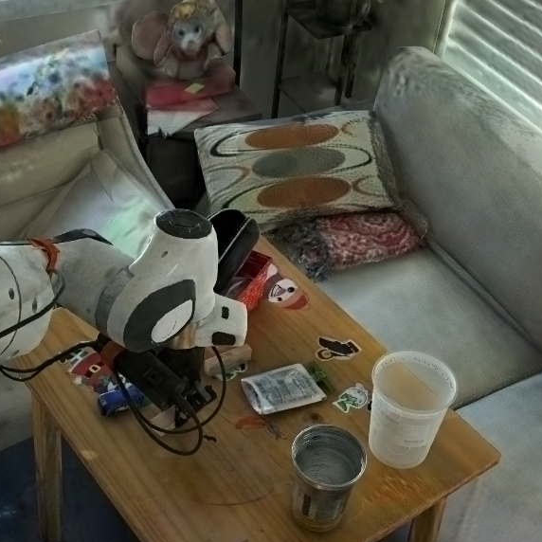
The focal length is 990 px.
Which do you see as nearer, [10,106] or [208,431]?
[208,431]

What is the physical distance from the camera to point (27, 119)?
2450mm

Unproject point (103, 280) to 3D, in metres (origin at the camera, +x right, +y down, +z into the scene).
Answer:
(-0.193, 0.010, 1.134)

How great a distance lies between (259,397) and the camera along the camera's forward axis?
4.688ft

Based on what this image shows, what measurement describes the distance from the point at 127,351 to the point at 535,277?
136.9 cm

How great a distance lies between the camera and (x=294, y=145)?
2577 mm

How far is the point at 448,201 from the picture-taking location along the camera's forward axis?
2550mm

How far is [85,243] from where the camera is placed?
116.9 cm

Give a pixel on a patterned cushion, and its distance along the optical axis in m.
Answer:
(258, 171), 2.542 m

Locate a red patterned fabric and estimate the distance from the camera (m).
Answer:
(349, 237), 2.565 m

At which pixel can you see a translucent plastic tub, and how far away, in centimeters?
[419,375], 139.8 centimeters

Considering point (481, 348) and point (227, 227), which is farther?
point (481, 348)

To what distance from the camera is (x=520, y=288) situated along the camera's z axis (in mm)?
2388

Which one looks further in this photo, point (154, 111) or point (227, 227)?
point (154, 111)

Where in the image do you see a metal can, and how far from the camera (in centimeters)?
(329, 476), 132.6 centimeters

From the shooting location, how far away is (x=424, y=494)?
136.1cm

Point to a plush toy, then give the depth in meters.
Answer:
[192,60], 2.770 meters

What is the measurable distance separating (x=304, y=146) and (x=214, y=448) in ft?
4.38

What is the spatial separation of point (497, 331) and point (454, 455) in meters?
1.05

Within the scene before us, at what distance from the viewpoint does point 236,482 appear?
4.418 ft

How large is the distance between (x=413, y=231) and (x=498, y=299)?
295 mm

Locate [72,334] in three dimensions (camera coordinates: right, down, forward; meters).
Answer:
(-0.309, 0.100, 1.531)
